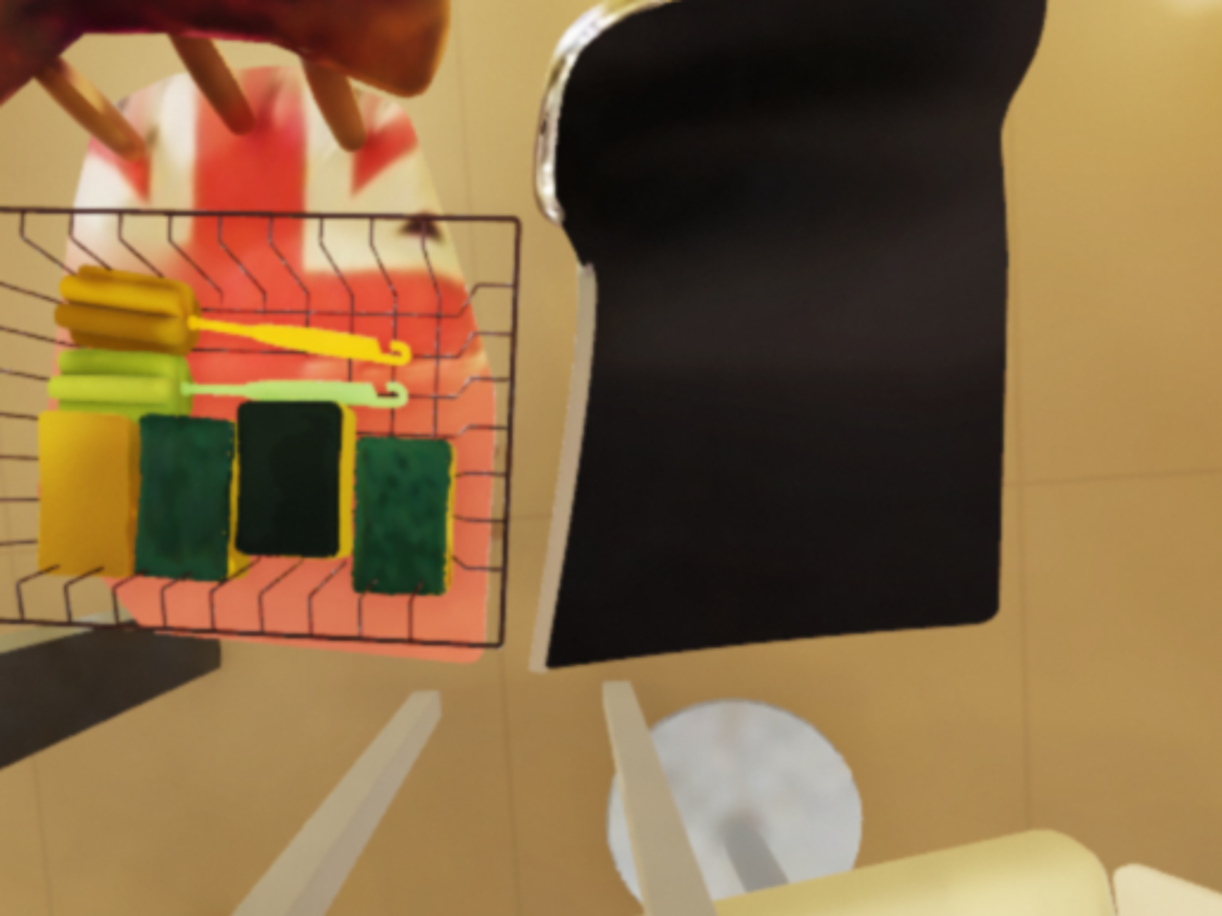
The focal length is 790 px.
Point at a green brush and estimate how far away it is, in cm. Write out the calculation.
Position in the image: (122, 387)
Opposite edges: (47, 383), (405, 401)
Size in the image = sqrt((405 - 47)^2 + (401 - 383)^2) = 358 px
Physical size ≈ 23.5 cm
Depth = focal length * physical size / size in the image = 790 * 23.5 / 358 = 51.9 cm
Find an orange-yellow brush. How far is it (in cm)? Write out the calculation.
Position in the image: (172, 307)
Opposite edges: (61, 301), (410, 360)
Size in the image = sqrt((410 - 61)^2 + (360 - 301)^2) = 354 px
Physical size ≈ 23.6 cm
Depth = focal length * physical size / size in the image = 790 * 23.6 / 354 = 52.7 cm
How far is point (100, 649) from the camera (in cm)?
95.7
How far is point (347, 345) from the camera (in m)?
0.54
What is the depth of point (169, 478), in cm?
53.0
